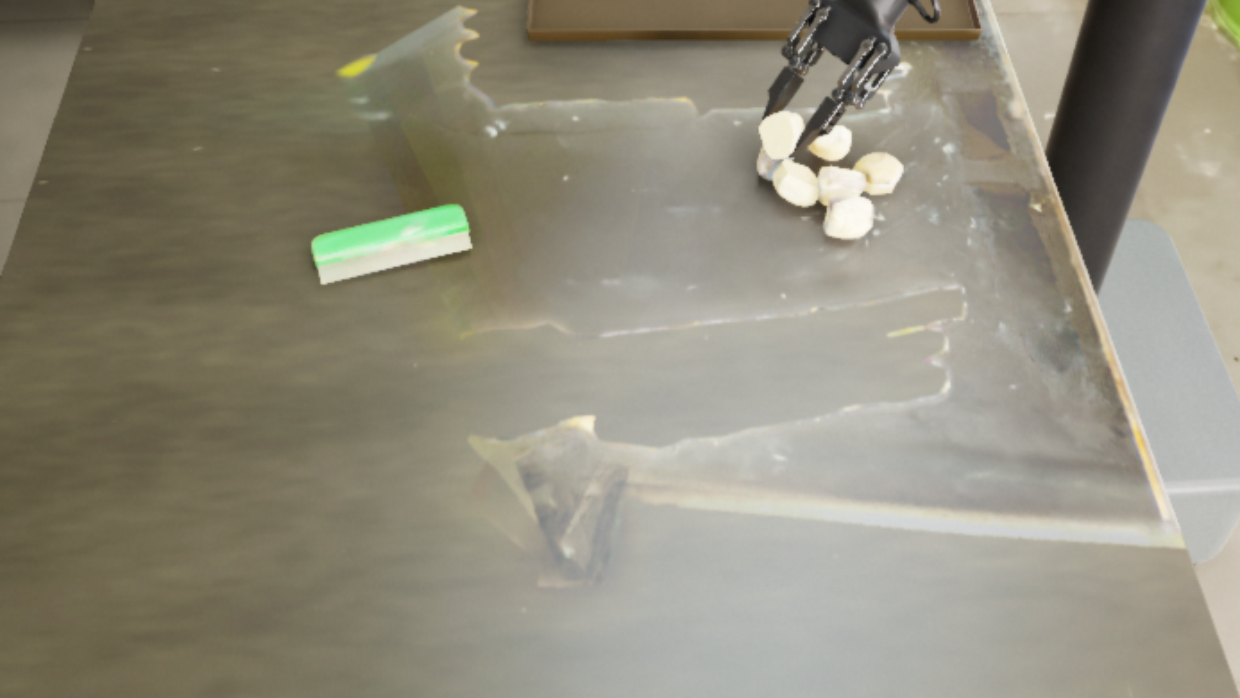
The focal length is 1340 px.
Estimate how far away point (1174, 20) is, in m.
1.521
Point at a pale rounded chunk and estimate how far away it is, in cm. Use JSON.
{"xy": [877, 170], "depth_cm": 119.0}
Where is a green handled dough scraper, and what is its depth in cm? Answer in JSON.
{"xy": [385, 238], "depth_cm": 114.1}
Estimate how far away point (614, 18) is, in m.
1.358
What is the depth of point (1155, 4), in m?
1.505
